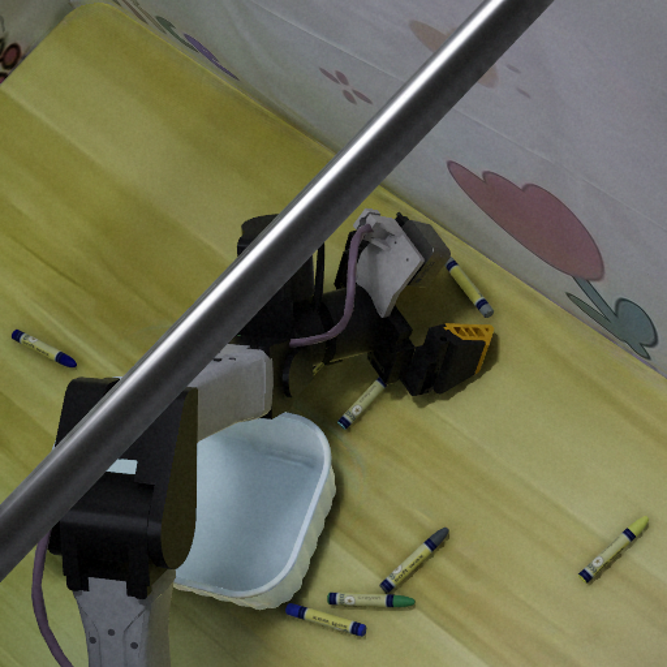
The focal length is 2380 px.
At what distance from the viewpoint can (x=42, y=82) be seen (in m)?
2.260

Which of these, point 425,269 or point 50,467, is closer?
point 50,467

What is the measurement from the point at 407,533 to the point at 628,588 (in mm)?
191

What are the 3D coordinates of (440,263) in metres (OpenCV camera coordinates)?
(0.087, -0.056, 1.923)

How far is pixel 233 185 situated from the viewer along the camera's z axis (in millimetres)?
2147

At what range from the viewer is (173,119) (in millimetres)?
2199

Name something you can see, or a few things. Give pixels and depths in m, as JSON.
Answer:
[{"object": "bright blue crayon", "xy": [313, 615], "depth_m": 1.923}, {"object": "green crayon", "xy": [353, 597], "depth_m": 1.920}, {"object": "dark blue crayon", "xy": [16, 334], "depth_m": 2.124}]

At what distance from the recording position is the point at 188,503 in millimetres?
1657

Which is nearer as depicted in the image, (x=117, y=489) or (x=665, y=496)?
(x=117, y=489)

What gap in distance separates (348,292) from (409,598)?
0.255 m

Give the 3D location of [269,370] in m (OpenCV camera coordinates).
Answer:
(-0.049, 0.028, 1.823)

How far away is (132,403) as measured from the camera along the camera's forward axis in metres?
0.838

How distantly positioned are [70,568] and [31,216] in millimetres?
614

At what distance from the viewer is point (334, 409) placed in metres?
2.016

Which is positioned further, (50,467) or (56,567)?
(56,567)

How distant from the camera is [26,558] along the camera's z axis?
2.030 meters

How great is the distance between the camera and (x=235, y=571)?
1965 millimetres

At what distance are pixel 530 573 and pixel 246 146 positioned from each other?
506mm
